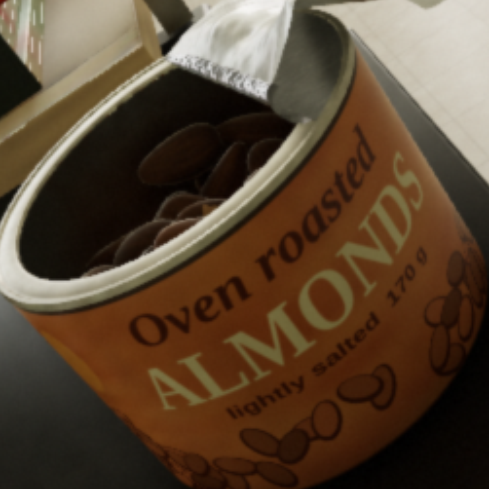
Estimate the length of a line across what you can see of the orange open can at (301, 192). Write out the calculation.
True size ~ 9.1 cm
Edge pixels: (168, 52), (463, 362)
Apparent size = sqrt((463 - 168)**2 + (362 - 52)**2) = 428 px
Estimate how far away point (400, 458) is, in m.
0.189
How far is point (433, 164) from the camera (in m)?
0.252
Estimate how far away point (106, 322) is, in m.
0.176
